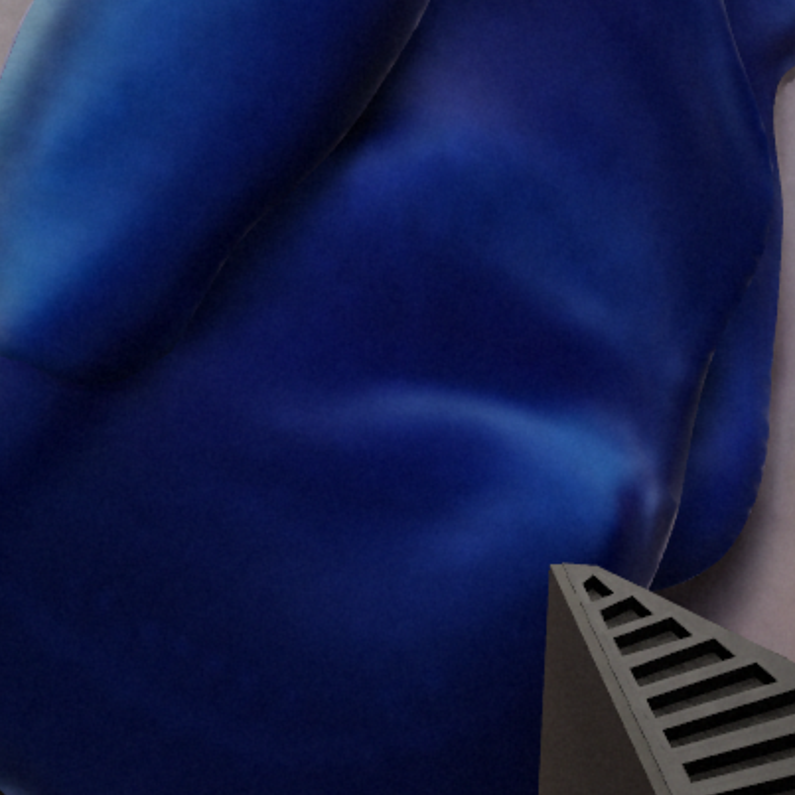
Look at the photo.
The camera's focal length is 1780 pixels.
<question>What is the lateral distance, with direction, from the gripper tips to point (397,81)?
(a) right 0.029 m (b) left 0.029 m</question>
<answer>a</answer>
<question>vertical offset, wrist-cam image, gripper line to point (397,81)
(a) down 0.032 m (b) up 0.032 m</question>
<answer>b</answer>
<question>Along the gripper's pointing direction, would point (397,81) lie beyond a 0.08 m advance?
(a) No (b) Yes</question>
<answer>b</answer>
